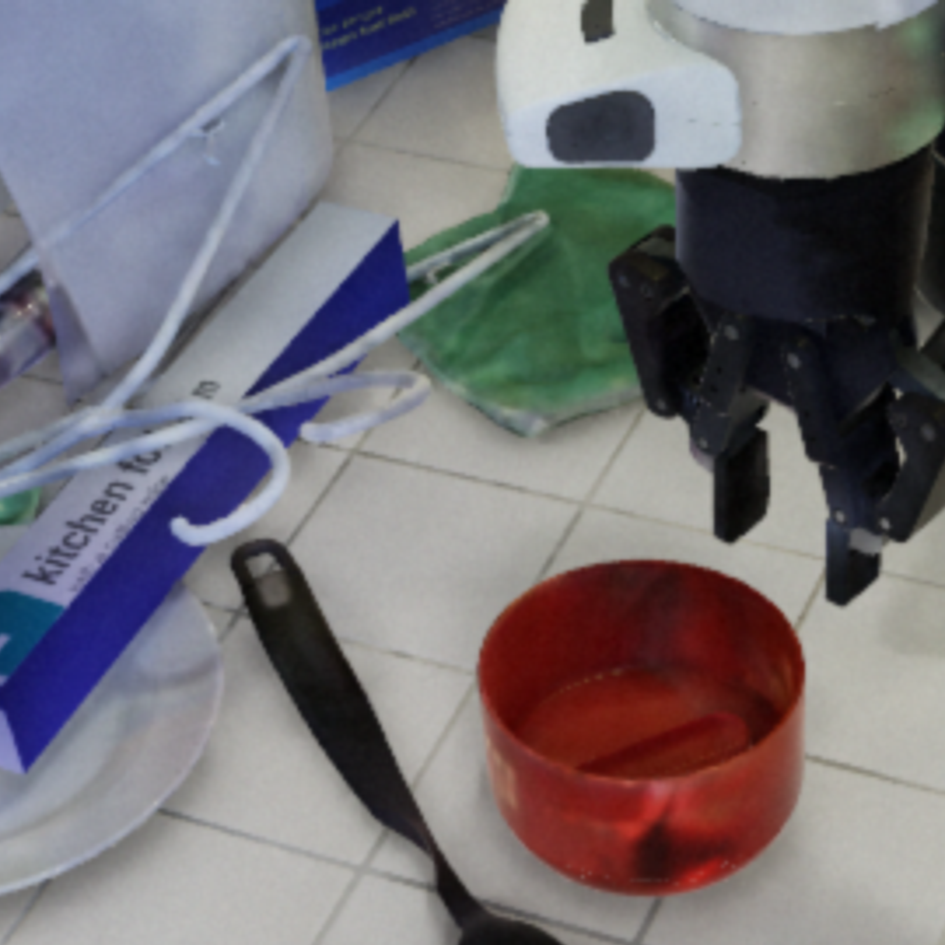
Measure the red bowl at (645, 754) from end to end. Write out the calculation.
Physical size ~ 11.7 cm
Endpoints: (483, 728), (804, 728)
Apparent size = 804 - 483 = 321 px
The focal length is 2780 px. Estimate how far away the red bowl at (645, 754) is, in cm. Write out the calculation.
Depth = focal length * physical size / apparent size = 2780 * 11.7 / 321 = 101.3 cm
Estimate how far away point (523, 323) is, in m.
1.28
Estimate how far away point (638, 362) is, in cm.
91.2
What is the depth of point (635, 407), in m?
1.25
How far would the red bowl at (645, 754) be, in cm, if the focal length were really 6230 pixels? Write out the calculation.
Depth = focal length * physical size / apparent size = 6230 * 11.7 / 321 = 227.1 cm
